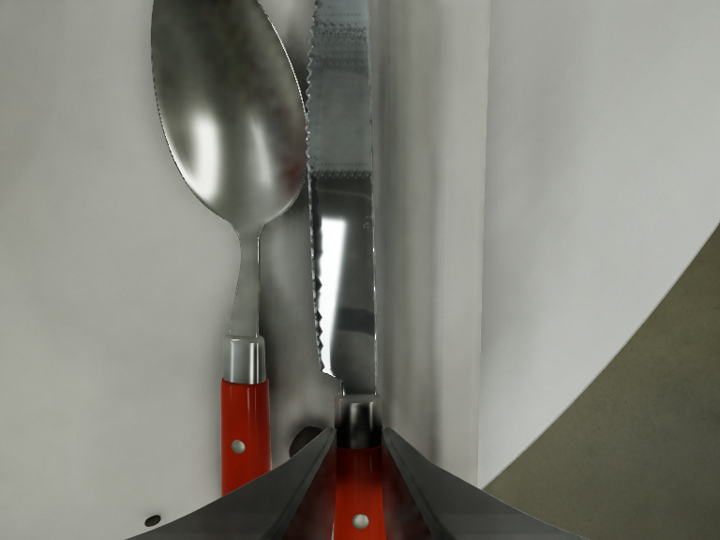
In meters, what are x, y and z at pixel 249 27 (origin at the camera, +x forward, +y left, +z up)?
(0.090, 0.026, 0.056)

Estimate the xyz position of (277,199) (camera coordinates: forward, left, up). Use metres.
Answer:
(0.111, 0.024, 0.020)

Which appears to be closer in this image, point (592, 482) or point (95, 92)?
point (95, 92)

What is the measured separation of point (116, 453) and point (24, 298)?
0.057 m

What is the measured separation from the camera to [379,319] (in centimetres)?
12.3

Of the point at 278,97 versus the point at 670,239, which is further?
the point at 670,239

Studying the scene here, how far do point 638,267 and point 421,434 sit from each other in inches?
3.62

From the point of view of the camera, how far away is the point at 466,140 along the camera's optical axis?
8.9 centimetres

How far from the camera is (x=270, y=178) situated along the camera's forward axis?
0.111 m

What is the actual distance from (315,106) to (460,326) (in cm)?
6.5

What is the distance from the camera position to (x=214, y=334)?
12.2cm

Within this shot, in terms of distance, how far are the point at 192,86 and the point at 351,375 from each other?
8.7 centimetres

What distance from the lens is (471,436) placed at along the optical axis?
3.98 inches

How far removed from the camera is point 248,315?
0.377 feet

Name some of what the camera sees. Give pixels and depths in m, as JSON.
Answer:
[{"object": "red handled spoon", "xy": [253, 102], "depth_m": 0.103}]

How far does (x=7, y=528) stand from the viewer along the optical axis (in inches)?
5.14

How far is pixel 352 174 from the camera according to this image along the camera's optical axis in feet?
0.314
